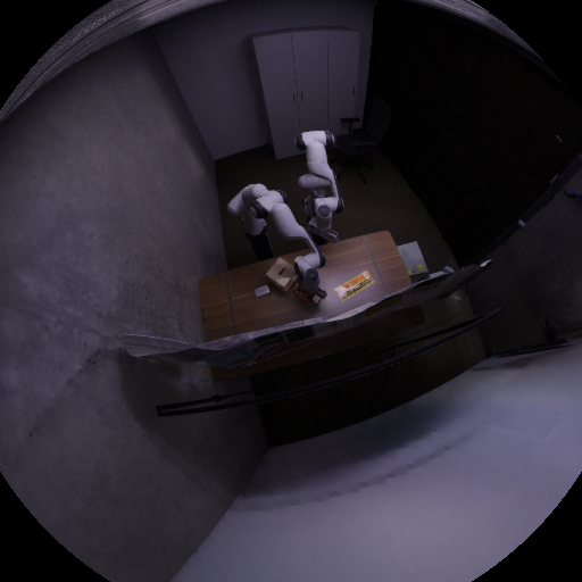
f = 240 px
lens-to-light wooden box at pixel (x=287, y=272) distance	1.49 meters
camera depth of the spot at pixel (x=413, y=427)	1.37 meters
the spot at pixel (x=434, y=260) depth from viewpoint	2.44 meters
